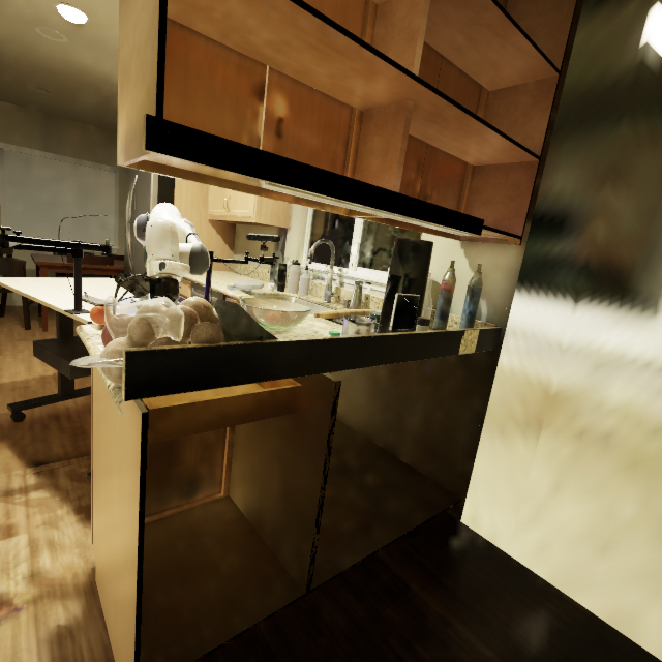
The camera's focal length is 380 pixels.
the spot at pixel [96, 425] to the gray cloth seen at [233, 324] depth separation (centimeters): 33
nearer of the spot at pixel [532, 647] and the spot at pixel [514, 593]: spot at pixel [532, 647]
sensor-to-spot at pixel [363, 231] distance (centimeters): 248
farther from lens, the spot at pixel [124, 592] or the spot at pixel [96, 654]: spot at pixel [96, 654]
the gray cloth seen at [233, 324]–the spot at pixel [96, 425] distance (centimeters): 70
